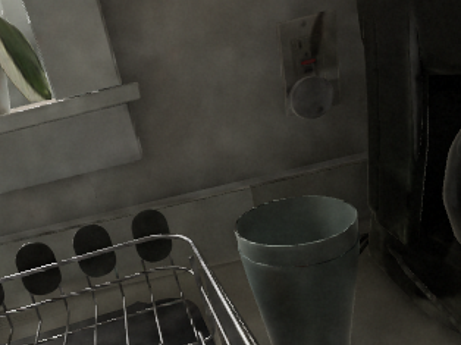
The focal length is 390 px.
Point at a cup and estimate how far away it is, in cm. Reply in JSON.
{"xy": [326, 229], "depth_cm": 32.1}
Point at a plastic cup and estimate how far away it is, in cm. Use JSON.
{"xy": [323, 323], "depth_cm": 28.0}
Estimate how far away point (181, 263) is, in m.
0.569
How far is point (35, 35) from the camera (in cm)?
46.4
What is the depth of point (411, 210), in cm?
36.3
